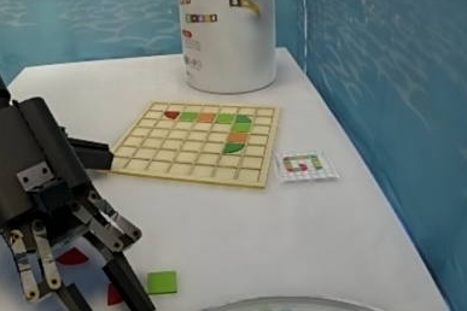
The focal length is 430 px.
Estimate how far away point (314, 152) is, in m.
0.543
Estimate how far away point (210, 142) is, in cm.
59.0
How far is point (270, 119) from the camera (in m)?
0.636
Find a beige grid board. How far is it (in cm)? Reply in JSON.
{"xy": [165, 150], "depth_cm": 58.2}
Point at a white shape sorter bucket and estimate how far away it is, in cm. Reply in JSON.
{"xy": [220, 31], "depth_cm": 69.5}
